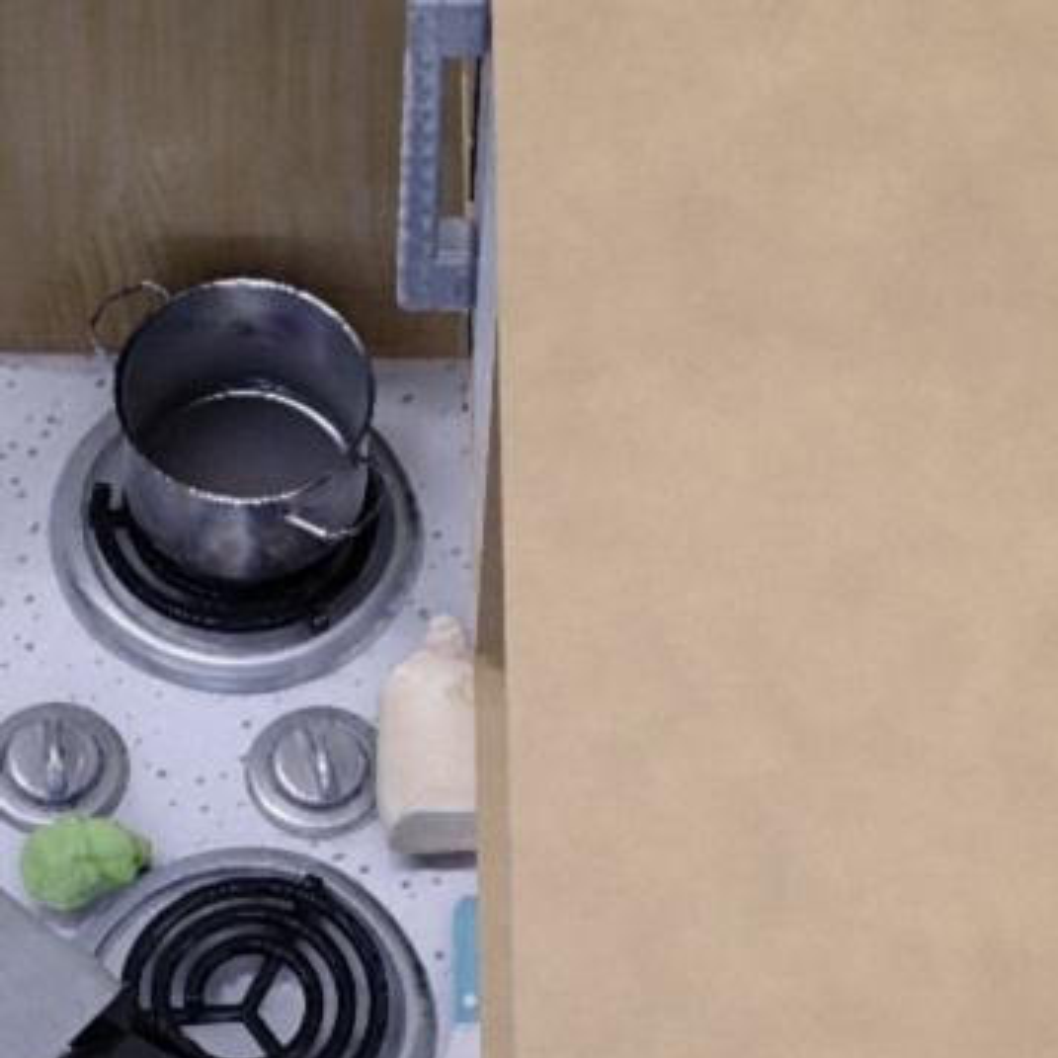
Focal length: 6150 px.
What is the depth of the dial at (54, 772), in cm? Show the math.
Actual size ≈ 3.4 cm
Edge pixels: (54, 714), (54, 809)
Apparent size = 809 - 714 = 95 px
Distance from the camera = focal length * actual size / apparent size = 6150 * 3.4 / 95 = 220.1 cm
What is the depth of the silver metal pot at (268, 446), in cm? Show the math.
Actual size ≈ 10.9 cm
Edge pixels: (216, 281), (281, 574)
Apparent size = sqrt((281 - 216)^2 + (574 - 281)^2) = 300 px
Distance from the camera = focal length * actual size / apparent size = 6150 * 10.9 / 300 = 223.4 cm
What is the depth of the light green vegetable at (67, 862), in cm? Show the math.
Actual size ≈ 4.3 cm
Edge pixels: (23, 883), (133, 831)
Apparent size = sqrt((133 - 23)^2 + (883 - 831)^2) = 122 px
Distance from the camera = focal length * actual size / apparent size = 6150 * 4.3 / 122 = 216.8 cm
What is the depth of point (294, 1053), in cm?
217.1
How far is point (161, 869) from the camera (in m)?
2.21
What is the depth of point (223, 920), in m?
2.19
